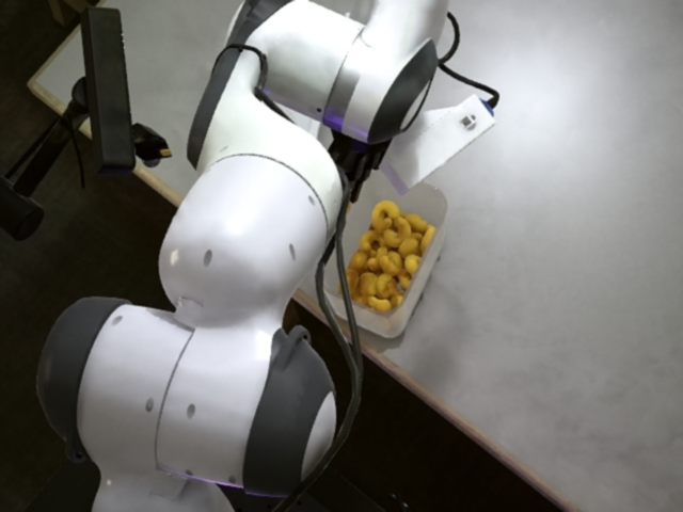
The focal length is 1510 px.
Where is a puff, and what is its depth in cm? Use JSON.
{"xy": [378, 209], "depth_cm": 176.8}
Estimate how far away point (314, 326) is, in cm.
256.7
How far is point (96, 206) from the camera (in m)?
2.653
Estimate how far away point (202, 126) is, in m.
1.193
